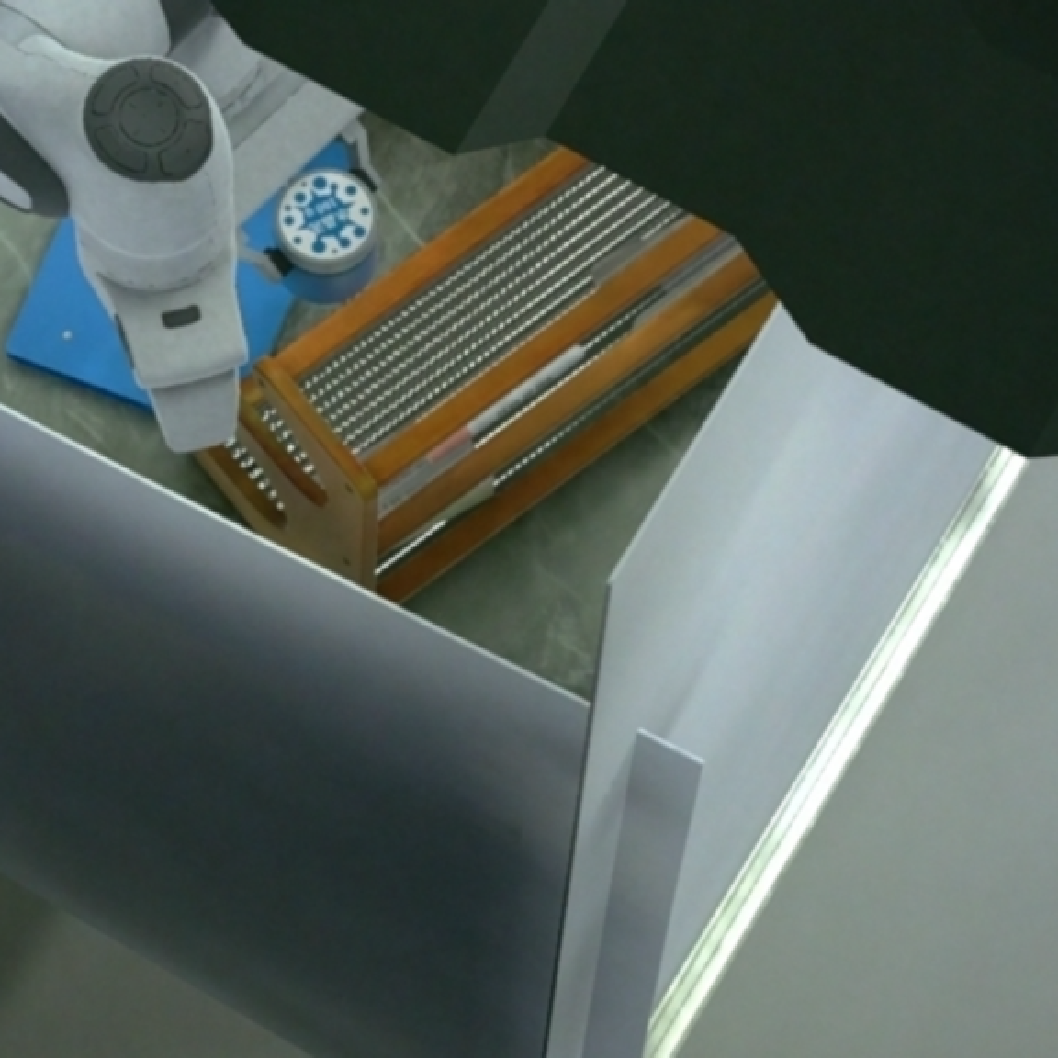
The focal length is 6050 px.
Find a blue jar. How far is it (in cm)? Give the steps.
Position in the image: (353, 280)
Edge pixels: (285, 286), (376, 262)
Size in the image = √((376 − 285)² + (286 − 262)²) = 94 px
Actual size ≈ 6.0 cm
Depth = focal length × actual size ÷ size in the image = 6050 × 6.0 ÷ 94 = 386.2 cm
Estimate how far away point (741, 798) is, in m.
3.607
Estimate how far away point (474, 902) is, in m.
3.377
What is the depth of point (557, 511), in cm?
391.3
